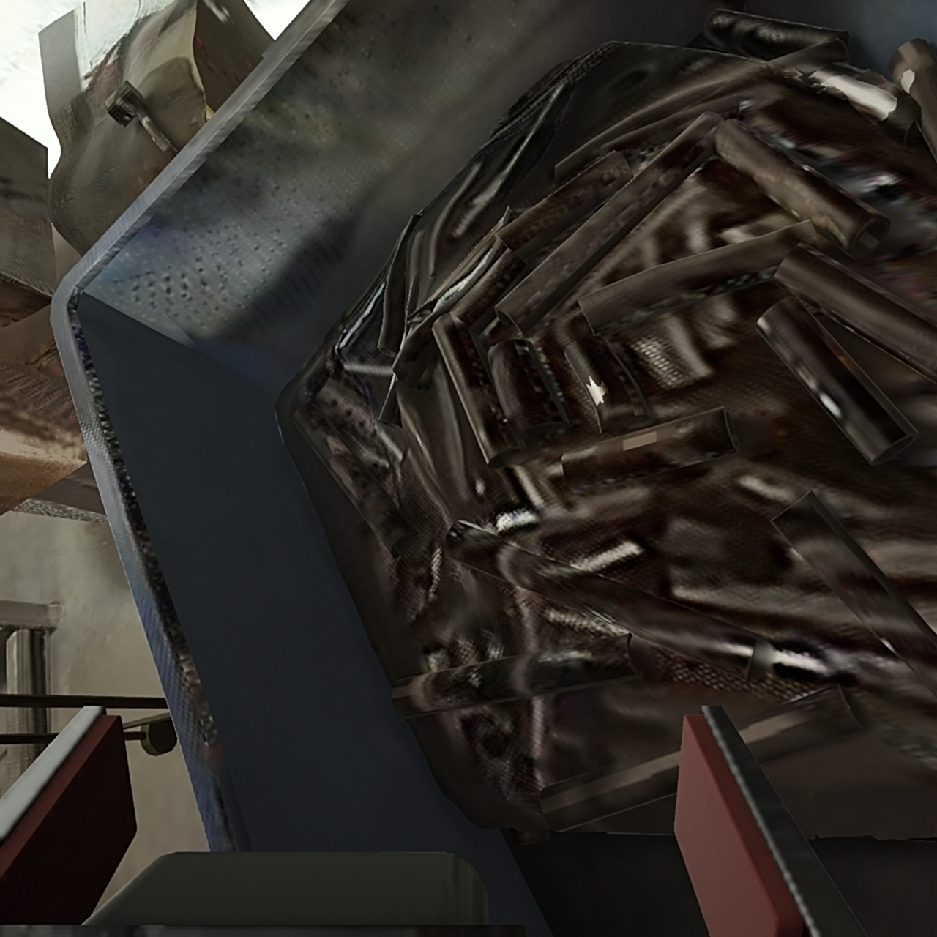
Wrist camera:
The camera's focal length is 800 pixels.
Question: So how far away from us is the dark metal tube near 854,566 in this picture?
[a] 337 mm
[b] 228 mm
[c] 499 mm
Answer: [b] 228 mm

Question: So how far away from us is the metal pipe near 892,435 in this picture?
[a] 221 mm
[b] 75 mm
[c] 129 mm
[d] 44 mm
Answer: [a] 221 mm

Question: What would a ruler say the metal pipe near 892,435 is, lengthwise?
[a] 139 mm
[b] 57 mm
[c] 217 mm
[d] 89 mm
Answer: [b] 57 mm

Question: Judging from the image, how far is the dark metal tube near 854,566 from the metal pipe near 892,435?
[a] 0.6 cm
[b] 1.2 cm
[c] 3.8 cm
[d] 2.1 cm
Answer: [c] 3.8 cm

